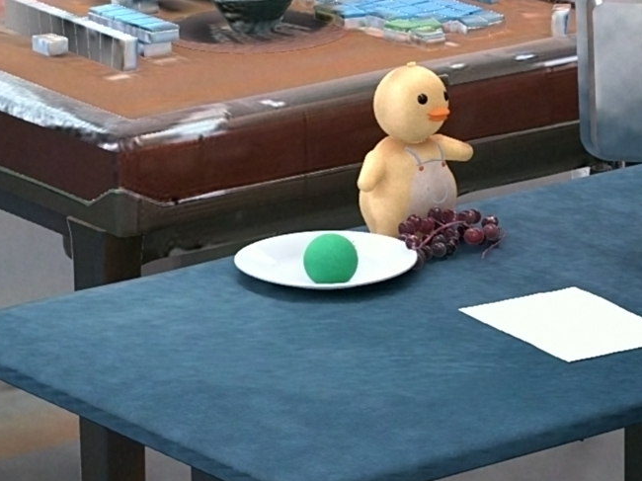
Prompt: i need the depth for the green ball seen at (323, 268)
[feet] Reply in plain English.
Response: About 14.6 feet.

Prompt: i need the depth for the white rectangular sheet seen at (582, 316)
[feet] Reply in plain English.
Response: About 14.3 feet.

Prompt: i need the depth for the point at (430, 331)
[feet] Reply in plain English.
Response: About 14.2 feet.

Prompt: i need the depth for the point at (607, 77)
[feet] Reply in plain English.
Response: About 14.7 feet.

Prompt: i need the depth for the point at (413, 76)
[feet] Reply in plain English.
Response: About 15.1 feet.

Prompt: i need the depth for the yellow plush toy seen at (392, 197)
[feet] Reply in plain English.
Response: About 15.1 feet.

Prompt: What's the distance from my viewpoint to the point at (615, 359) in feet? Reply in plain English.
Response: Close to 13.9 feet.

